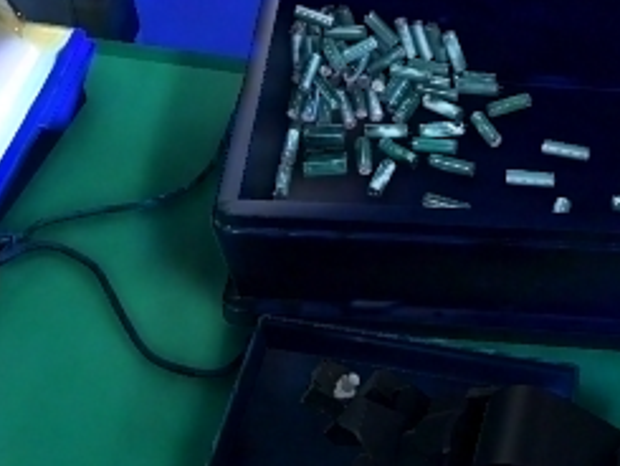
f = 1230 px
Q: What's the depth to pixel (54, 79), in meters? No need to be exact.
A: 1.3 meters
Q: If I'm looking through this camera, how far away is the capacitors @ (421, 77), in meters? No need to be exact.
A: 1.2 meters
Q: Please determine whether pixel (289, 16) is closer to the camera than pixel (186, 1). Write 1 for yes and 0 for no.
A: 1
Q: Roughly how far is the capacitors @ (421, 77) from pixel (99, 196) in the actual scene, in meters? No need to be exact.
A: 0.3 meters
Q: How long would a straight line from pixel (406, 312) to pixel (186, 1) be, in meters? No need to be exact.
A: 0.7 meters
Q: Tell me the distance from the viewpoint to pixel (107, 348). Give it in meters. No need to be exact.
A: 1.1 meters
Q: Range to pixel (99, 196), in meters? No need to be exact.
A: 1.2 meters
Q: Relative to the camera, is pixel (325, 97) nearer than pixel (406, 312)? Write 1 for yes and 0 for no.
A: 0
